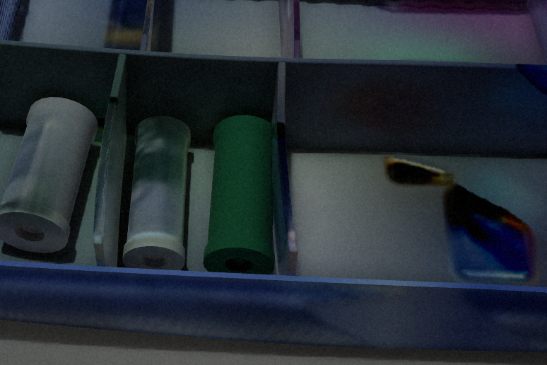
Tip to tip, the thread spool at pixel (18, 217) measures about 4.0cm.
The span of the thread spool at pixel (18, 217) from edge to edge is 1.7cm.
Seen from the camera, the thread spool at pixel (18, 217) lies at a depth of 20.3cm.
